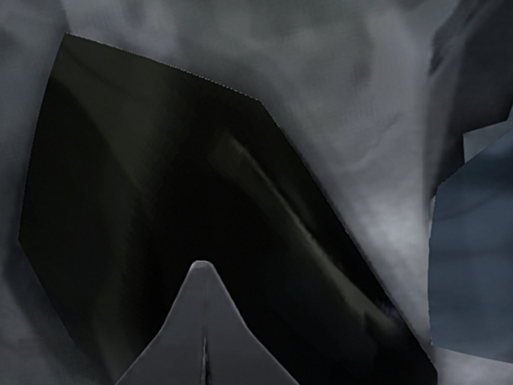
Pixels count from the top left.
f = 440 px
Should the arm shift up or down, in the image from its camera, to be aimed at the point at (118,78)?
Answer:
Up
How far is it from the fingertips to the point at (460,188)?
Answer:
Roughly 0.084 meters
Please say if the point at (118,78) is on the left or right of the tool.
Answer:
Left
How much lateral travel brings the tool tip in line with the point at (249,203)?
Answer:
0.018 meters to the right
what depth is the point at (118,78) at
Answer:
Roughly 0.164 meters
how far ahead along the gripper direction is the point at (249,203)
Answer:
Roughly 0.051 meters
